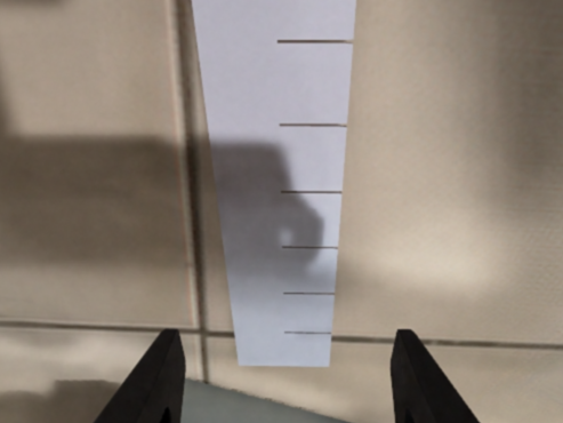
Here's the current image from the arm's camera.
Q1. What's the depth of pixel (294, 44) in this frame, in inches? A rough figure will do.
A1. about 4 inches

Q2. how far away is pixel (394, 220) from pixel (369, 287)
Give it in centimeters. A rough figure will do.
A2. about 3 centimeters

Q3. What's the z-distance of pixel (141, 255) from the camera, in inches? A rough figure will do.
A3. about 6 inches

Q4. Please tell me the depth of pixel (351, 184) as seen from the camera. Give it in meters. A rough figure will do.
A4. about 0.13 meters

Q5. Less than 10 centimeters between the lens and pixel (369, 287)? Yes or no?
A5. no

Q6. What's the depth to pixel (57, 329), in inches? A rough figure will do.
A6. about 7 inches

